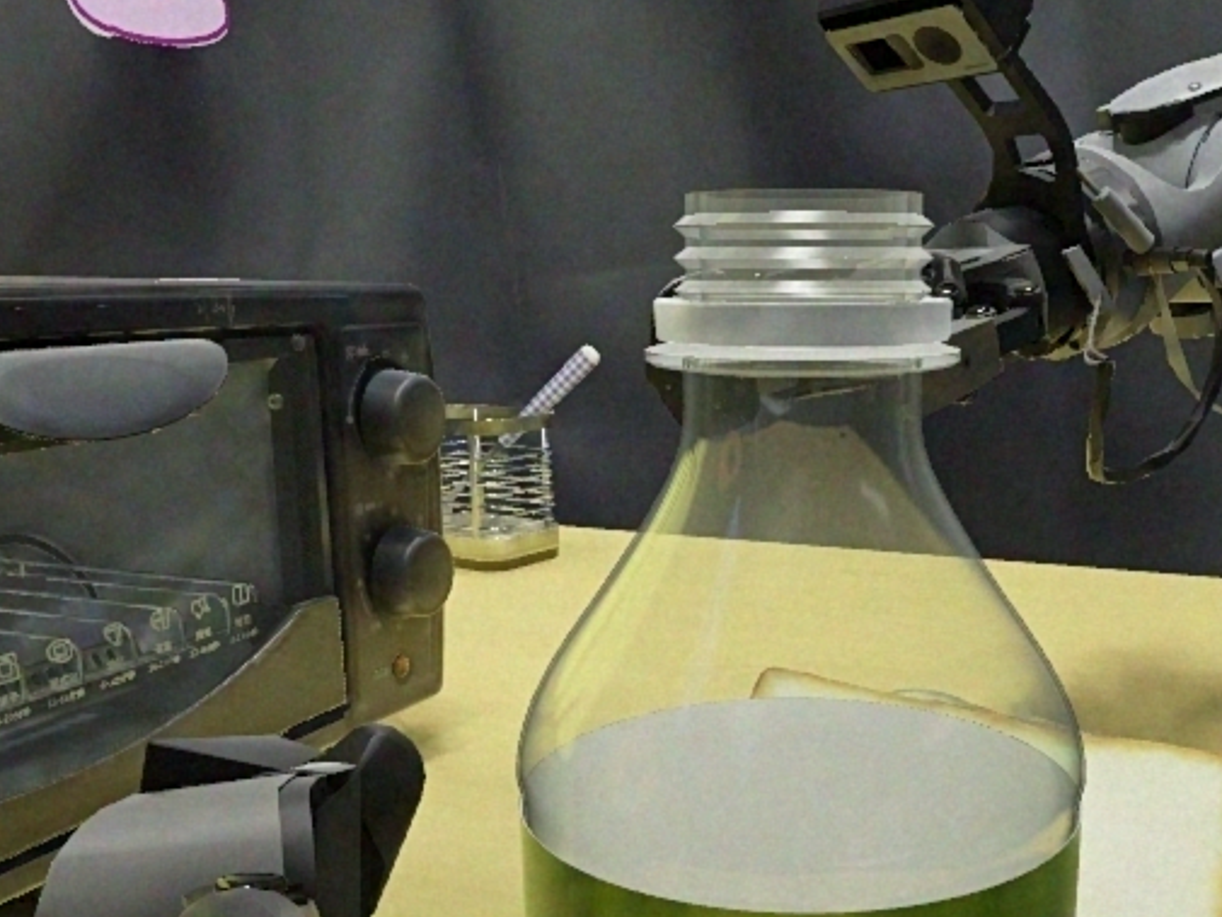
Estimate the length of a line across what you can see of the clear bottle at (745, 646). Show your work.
Physical span ≈ 5.1 cm
Edge pixels: (559, 646), (1039, 646)
Span in the image = 1039 − 559 = 480 px
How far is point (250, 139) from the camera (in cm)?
120.1
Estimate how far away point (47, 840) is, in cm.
41.9
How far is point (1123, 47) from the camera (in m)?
1.268
